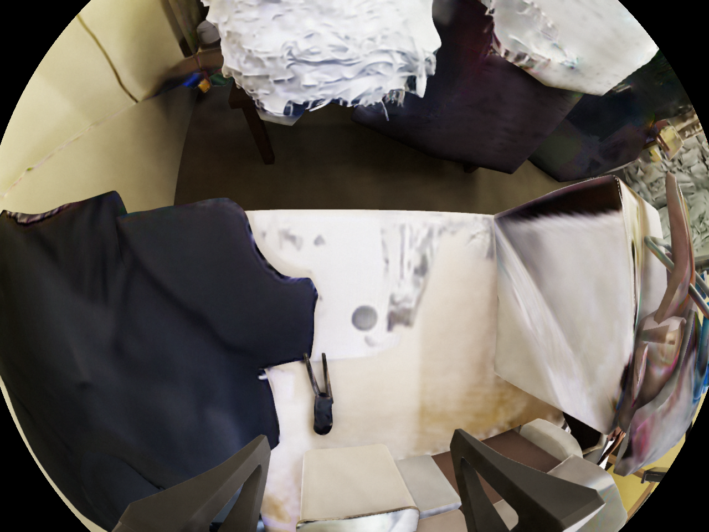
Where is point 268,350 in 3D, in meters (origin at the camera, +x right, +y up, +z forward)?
(-0.070, -0.069, 0.195)

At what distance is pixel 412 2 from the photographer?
25.8 cm

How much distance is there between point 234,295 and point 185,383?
8.9cm

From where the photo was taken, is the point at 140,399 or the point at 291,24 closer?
the point at 140,399

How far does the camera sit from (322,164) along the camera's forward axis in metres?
0.970

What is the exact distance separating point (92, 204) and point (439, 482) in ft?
1.411

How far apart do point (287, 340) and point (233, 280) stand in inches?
2.53

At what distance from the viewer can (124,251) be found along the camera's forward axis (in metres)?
0.166

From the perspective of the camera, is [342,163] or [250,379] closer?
[250,379]

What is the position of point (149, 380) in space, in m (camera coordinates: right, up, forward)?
(-0.172, -0.096, 0.154)

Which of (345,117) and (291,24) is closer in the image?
(291,24)

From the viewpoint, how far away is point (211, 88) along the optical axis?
92.4 centimetres

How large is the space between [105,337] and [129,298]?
0.150 ft

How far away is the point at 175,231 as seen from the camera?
7.21 inches

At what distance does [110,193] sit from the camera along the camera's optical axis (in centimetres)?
17.0

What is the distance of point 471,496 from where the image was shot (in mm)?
70

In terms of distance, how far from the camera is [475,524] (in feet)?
0.192
